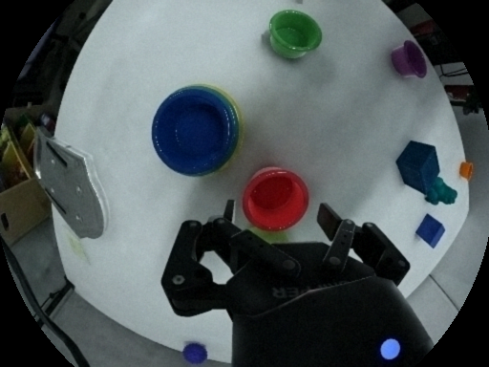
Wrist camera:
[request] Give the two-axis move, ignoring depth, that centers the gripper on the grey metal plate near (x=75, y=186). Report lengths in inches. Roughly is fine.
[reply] left: 12 / up: 0
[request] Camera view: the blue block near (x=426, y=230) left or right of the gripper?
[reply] right
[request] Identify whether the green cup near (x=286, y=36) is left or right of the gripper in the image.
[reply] right
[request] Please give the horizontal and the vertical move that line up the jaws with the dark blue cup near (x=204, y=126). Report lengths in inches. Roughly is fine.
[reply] left: 3 / up: 3
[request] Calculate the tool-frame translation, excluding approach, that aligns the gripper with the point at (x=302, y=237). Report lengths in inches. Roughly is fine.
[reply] right: 2 / down: 3
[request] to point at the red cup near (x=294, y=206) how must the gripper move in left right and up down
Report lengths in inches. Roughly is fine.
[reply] right: 1 / down: 0
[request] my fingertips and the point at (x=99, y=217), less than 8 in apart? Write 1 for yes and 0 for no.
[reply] 0
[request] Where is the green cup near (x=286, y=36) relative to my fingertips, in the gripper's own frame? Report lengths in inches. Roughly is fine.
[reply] right: 1 / up: 7 / forward: 1
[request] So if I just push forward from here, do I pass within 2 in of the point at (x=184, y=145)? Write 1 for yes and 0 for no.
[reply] 0
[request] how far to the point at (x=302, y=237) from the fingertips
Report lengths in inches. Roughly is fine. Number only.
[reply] 4
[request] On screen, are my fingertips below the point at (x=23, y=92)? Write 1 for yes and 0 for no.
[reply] 1
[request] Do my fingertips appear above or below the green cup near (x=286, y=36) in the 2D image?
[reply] below
